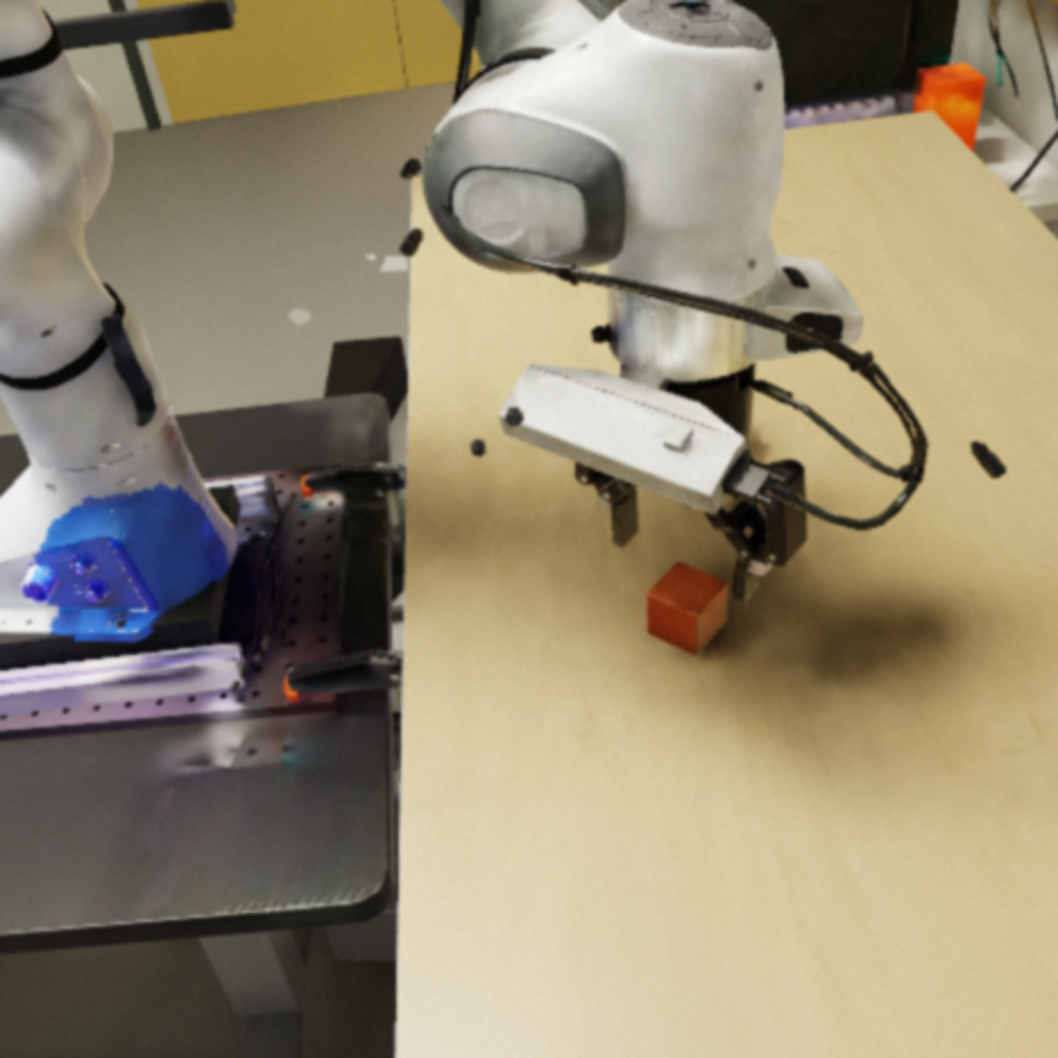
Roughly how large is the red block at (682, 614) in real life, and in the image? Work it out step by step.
Actual size ≈ 5.4 cm
Opposite edges: (668, 642), (704, 571)
Size in the image = √((704 − 668)² + (642 − 571)²) = 80 px
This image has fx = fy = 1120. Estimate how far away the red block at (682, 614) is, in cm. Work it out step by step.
Distance from the camera = focal length × actual size / size in the image = 1120 × 5.4 / 80 = 75.6 cm
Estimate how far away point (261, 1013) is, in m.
1.359
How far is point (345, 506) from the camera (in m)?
1.050
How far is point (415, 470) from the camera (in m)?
0.944
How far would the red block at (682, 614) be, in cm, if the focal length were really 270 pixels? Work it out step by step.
Distance from the camera = focal length × actual size / size in the image = 270 × 5.4 / 80 = 18.2 cm
